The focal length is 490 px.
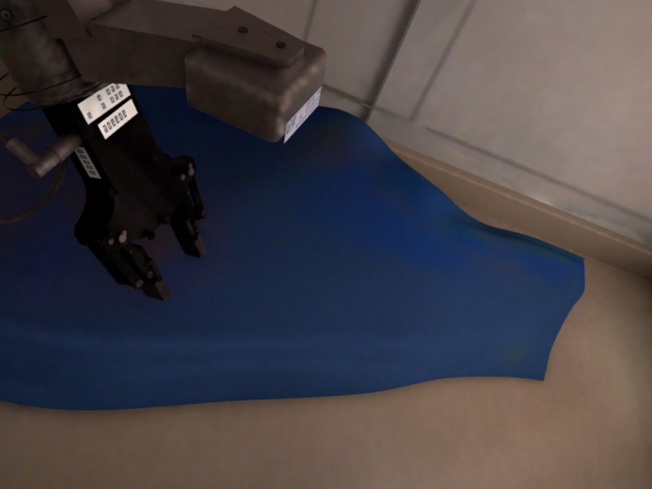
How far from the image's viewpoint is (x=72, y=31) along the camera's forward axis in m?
0.218

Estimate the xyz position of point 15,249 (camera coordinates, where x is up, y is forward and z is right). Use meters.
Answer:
(-0.004, 0.391, -0.250)

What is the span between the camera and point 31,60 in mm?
232

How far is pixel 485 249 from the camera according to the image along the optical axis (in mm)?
516

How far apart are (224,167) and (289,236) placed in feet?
0.325

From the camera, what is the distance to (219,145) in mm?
504

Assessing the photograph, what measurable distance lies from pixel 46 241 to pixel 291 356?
0.223 metres

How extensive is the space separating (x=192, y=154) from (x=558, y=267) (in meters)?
0.399

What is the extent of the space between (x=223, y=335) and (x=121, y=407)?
0.097 meters

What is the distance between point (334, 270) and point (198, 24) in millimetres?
280

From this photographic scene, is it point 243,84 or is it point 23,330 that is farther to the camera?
point 23,330

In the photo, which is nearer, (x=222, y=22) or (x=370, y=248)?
(x=222, y=22)

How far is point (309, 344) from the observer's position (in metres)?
0.422

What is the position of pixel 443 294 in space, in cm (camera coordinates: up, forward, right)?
(-4.8, 48.4, 11.4)

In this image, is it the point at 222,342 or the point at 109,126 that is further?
the point at 222,342

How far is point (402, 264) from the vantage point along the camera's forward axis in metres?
0.479

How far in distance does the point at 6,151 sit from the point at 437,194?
42.4 cm

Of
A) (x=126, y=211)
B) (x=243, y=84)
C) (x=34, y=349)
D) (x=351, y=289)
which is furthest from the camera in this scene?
(x=351, y=289)

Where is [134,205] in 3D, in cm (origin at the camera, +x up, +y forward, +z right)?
(2.4, 30.2, -11.8)

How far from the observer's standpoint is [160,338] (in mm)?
385

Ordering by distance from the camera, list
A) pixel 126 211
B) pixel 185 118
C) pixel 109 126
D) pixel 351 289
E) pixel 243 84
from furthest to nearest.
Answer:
pixel 185 118 → pixel 351 289 → pixel 126 211 → pixel 109 126 → pixel 243 84

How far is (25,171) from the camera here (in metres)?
0.439

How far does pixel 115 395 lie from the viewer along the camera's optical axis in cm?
38.2
